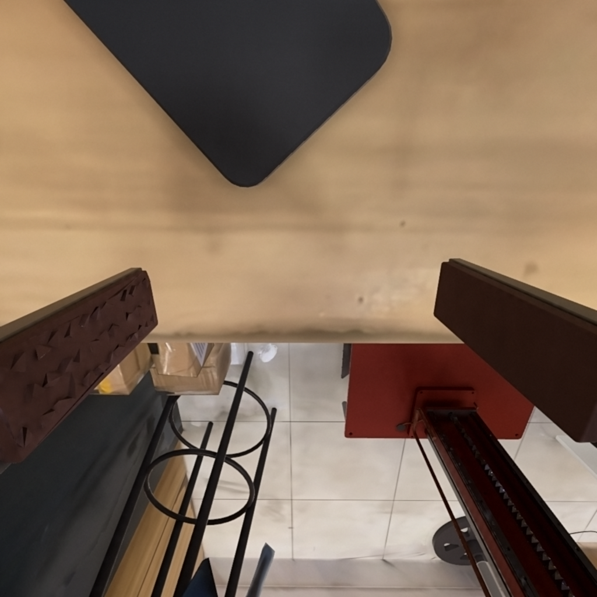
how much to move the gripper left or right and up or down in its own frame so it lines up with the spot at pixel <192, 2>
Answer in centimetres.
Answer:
left by 3.8 centimetres; up by 9.7 centimetres
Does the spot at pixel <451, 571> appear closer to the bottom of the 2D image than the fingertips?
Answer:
yes
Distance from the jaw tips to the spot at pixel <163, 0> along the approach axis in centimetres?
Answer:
4.9 centimetres
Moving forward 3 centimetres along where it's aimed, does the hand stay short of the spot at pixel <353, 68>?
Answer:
yes
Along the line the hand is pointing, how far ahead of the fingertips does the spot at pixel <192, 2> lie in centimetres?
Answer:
4.9 centimetres
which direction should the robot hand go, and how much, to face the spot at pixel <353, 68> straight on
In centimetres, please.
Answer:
right by 2.3 centimetres; up by 7.7 centimetres
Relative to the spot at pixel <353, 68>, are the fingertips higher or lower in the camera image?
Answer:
lower
